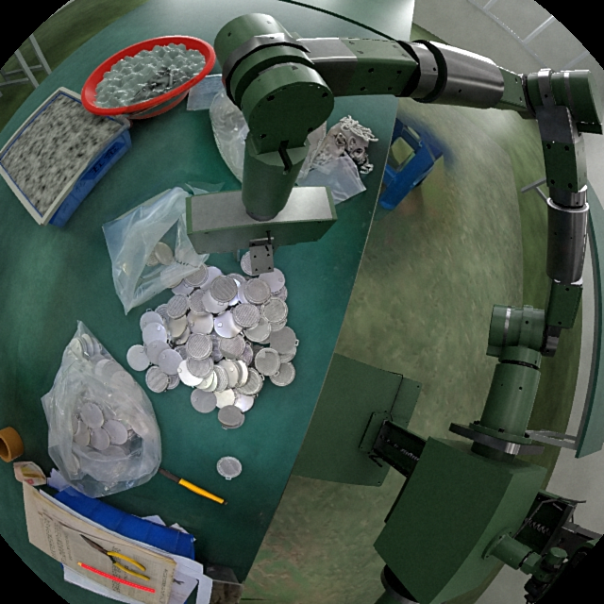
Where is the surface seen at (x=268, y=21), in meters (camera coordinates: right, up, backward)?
(-0.022, 0.181, -0.098)

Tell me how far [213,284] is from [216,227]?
6.29 inches

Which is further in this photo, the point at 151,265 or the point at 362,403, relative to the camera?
the point at 362,403

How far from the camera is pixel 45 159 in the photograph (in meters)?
0.272

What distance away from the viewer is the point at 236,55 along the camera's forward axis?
97 mm

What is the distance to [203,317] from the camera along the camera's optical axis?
14.67 inches

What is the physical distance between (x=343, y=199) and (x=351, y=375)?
0.691 m

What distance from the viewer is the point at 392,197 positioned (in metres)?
1.200

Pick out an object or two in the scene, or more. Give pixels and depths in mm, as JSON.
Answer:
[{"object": "container", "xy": [64, 137], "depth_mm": 284}, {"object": "white paper sheets", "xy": [190, 568], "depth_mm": 236}, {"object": "metal disc", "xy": [281, 379], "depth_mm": 399}]

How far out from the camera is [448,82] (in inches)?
4.97

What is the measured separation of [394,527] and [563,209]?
0.584 m

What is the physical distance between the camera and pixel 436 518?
28.5 centimetres

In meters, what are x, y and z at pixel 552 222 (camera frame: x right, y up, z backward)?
(0.334, 0.106, -0.224)

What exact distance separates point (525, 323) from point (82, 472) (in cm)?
78.2

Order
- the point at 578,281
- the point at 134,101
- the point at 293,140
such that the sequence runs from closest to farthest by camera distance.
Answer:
1. the point at 293,140
2. the point at 578,281
3. the point at 134,101

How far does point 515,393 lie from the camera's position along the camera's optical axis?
30.8 centimetres

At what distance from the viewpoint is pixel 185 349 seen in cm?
36.7

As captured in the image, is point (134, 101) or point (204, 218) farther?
point (134, 101)
